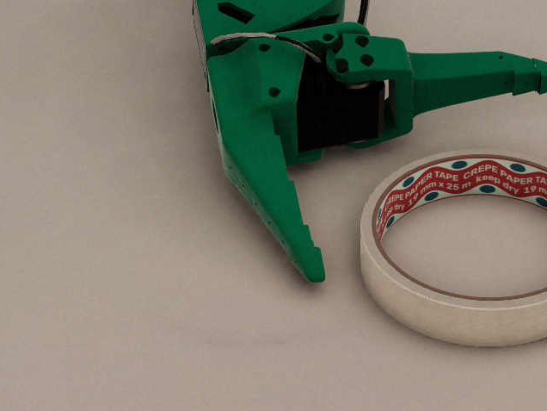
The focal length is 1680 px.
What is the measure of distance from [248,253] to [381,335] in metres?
0.07

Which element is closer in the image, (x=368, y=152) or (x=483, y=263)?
(x=483, y=263)

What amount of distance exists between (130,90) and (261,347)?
0.558 feet

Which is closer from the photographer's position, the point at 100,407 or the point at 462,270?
the point at 100,407

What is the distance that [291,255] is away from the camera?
61.8 centimetres

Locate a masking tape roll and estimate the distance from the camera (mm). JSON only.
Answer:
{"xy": [507, 328], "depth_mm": 586}

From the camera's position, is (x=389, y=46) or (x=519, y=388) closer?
(x=519, y=388)

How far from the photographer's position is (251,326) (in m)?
0.61

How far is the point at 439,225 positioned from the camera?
0.65 metres

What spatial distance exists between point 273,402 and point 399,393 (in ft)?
0.14

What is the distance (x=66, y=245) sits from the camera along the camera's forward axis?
2.117 ft

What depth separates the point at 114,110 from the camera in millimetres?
712

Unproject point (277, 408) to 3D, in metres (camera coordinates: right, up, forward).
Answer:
(0.001, -0.069, 0.574)

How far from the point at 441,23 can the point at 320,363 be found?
22.0cm

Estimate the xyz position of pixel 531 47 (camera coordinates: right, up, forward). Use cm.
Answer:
(11.3, 6.9, 73.5)

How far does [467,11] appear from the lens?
0.76 m

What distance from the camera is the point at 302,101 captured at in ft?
2.10

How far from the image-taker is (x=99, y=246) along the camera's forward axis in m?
0.64
